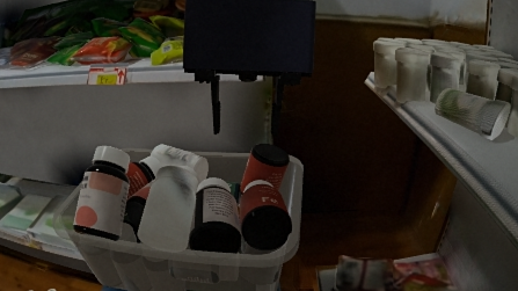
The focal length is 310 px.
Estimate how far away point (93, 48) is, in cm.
58.8
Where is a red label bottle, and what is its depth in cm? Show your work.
Position in the image: (262, 157)
Edge pixels: (246, 166), (283, 177)
Span in pixels = √((283 − 246)² + (177 − 166)²) = 39 px
True span ≈ 5.7 cm
Depth = focal length × true span / span in pixels = 310 × 5.7 / 39 = 45.3 cm
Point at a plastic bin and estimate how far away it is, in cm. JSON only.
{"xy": [255, 279], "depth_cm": 31.8}
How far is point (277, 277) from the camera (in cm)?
33.0
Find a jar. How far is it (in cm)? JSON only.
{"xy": [458, 103], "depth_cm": 30.2}
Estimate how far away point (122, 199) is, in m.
0.32
